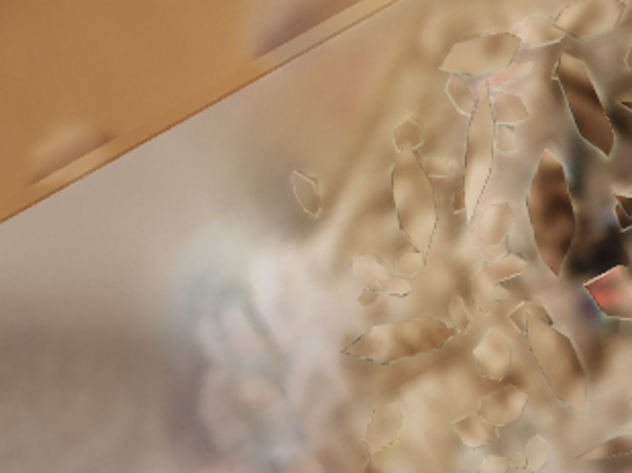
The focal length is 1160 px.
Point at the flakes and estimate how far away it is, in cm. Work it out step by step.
Location: (408, 194)
Edge pixels: (405, 143), (424, 256)
Size in pixels = √((424 − 405)² + (256 − 143)²) = 115 px
Actual size ≈ 3.3 cm
Depth = focal length × actual size / size in pixels = 1160 × 3.3 / 115 = 33.3 cm
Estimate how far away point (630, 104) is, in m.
0.326
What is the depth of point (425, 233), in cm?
32.7
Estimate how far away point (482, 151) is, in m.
0.327
